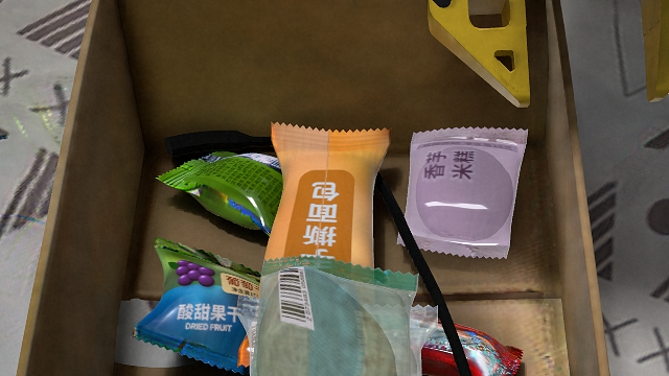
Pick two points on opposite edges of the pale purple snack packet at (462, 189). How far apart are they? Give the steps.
Physical size ≈ 3.6 cm
Edge pixels: (408, 185), (516, 194)
Size in pixels = √((516 − 408)² + (194 − 185)²) = 108 px
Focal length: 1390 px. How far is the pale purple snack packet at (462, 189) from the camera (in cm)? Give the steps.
Distance = focal length × physical size ÷ size in pixels = 1390 × 3.6 ÷ 108 = 46.3 cm
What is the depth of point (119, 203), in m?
0.47
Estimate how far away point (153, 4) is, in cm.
46.8
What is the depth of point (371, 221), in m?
0.45
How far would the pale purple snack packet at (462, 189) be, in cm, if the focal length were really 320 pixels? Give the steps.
Distance = focal length × physical size ÷ size in pixels = 320 × 3.6 ÷ 108 = 10.7 cm
